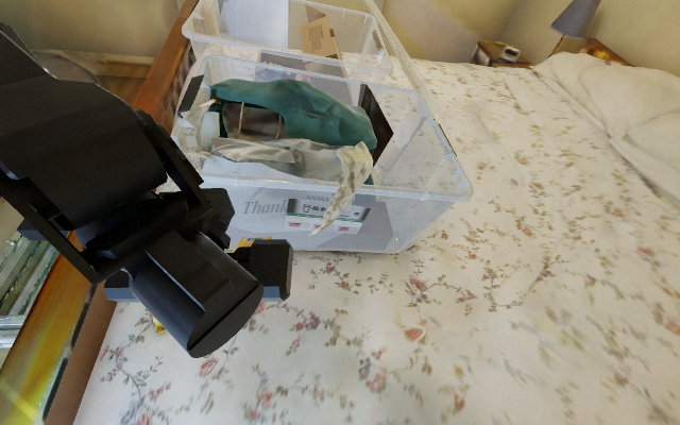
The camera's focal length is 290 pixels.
Depth to the crumpled plastic bag at column 309, row 155, please.
It's roughly 20.0 inches from the lens.
Range to the pillow at column 565, row 86?
55.0 inches from the camera.
Could you estimate how much farther the point at column 287, row 226 is from the camera than the point at column 288, row 290?
That's about 11.3 inches.
From this vantage point, how far off is the point at column 97, row 201?
Close to 5.9 inches.
From where the camera sits, does the point at column 517, row 367 lie nearer than the point at column 206, row 223? Yes or no?
No.
